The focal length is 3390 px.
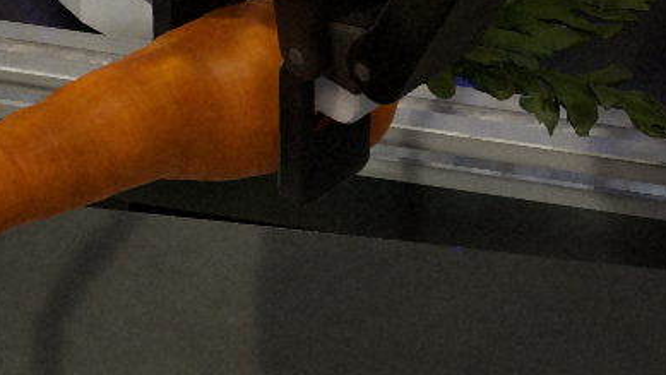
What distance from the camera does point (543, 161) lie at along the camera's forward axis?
1027 mm

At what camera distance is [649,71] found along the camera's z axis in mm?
1084

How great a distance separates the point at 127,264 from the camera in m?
0.90

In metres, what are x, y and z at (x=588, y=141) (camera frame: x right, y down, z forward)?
(0.077, -0.014, 1.025)

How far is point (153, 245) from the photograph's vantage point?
35.48 inches

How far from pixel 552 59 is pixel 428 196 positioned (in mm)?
73

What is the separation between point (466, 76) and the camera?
737 mm

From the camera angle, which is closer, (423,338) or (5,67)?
(423,338)

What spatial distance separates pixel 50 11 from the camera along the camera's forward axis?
1.10 metres

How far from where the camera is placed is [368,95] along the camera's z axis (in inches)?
26.14

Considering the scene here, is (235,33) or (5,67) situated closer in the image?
(235,33)

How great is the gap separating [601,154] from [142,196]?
0.15m

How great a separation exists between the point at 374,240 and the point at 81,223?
78 mm

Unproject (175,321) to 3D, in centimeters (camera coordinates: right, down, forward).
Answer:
(-4.1, 3.5, 87.9)

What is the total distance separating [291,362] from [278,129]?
0.18m

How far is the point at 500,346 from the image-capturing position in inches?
34.49

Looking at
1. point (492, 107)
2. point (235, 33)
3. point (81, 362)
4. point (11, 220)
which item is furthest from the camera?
point (492, 107)
